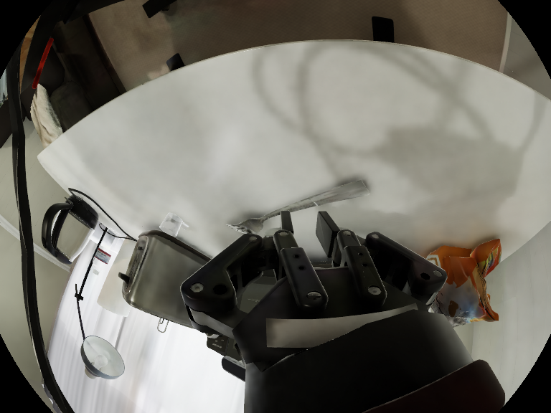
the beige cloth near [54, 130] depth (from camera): 0.635 metres.
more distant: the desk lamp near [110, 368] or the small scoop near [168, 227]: The desk lamp.
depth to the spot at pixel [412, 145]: 0.121 metres.
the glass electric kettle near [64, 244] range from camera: 0.404 metres.
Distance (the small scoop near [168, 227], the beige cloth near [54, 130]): 1.199 metres.
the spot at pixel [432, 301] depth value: 0.086 metres.
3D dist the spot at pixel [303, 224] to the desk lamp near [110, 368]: 1.038 metres.
